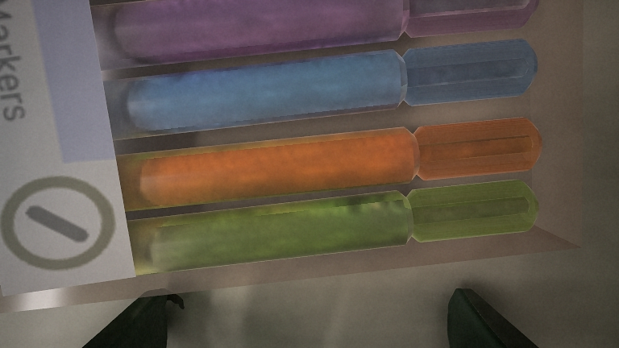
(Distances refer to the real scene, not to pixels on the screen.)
- Please give distance of the spot at (592, 23) from the spot at (618, 276). No need to be exact.
- roughly 3 in
- Determine whether the spot at (366, 335) is positioned farther from the camera than the spot at (79, 179).
- Yes.
- Give the 3D distance separating the spot at (366, 335) and the spot at (79, 179). No need to be exact.
- Estimated: 3 in.
- What depth would a depth sensor at the camera report for the spot at (618, 276)? No need to be exact.
- It's roughly 4 in from the lens.
- Estimate the distance between the camera and the spot at (591, 31). No need to be exact.
- Somewhere near 4 in.
